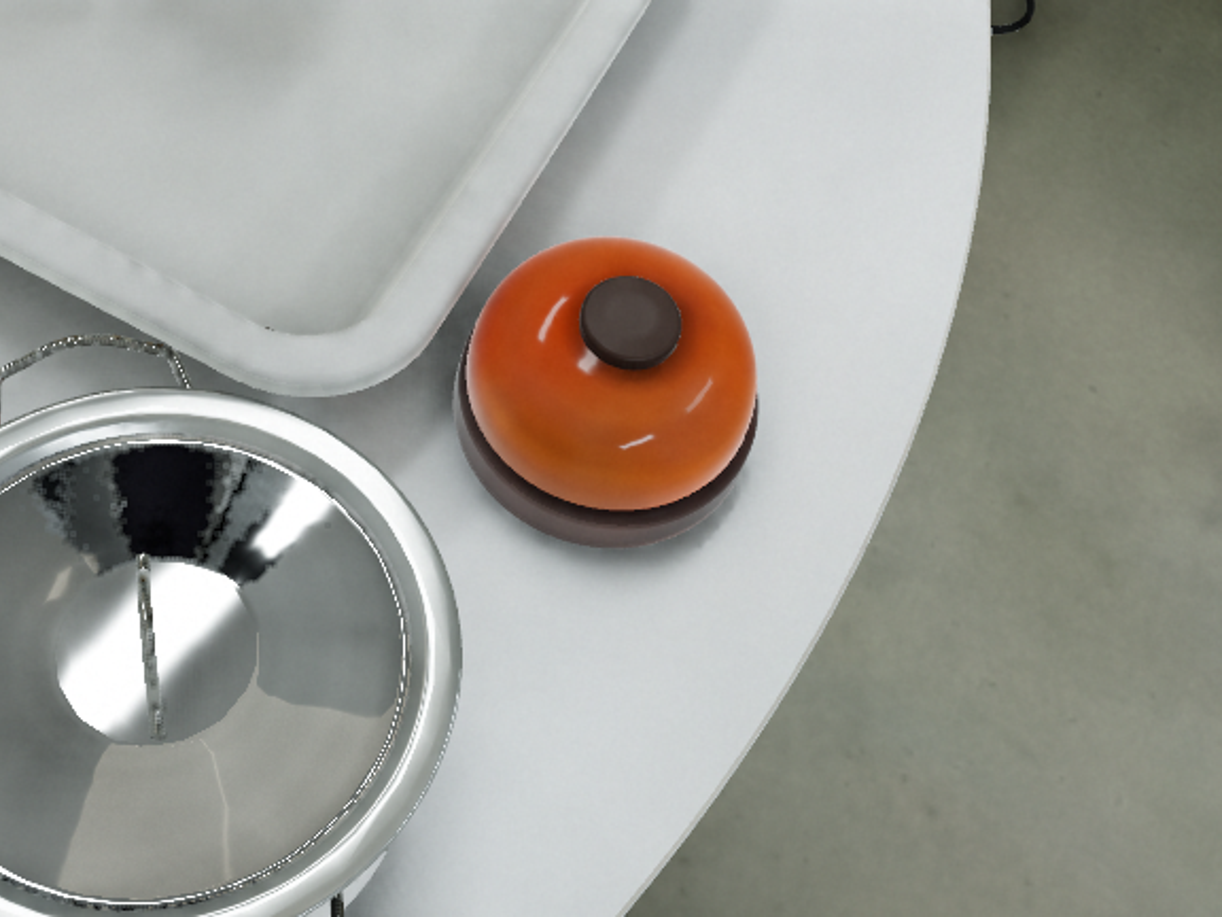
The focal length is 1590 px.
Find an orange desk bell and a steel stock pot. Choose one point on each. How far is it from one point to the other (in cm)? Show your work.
Orange desk bell: at (635, 368), depth ≈ 33.7 cm
Steel stock pot: at (7, 372), depth ≈ 28.7 cm
Difference in the image plane ≈ 11.1 cm
Depth difference = 33.7 - 28.7 = 5.0 cm
Distance = sqrt(difference in the image plane^2 + depth difference^2) = sqrt(11.1^2 + 5.0^2) = 12.2 cm
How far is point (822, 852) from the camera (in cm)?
108.8
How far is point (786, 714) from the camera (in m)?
1.125
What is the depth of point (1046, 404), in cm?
128.8
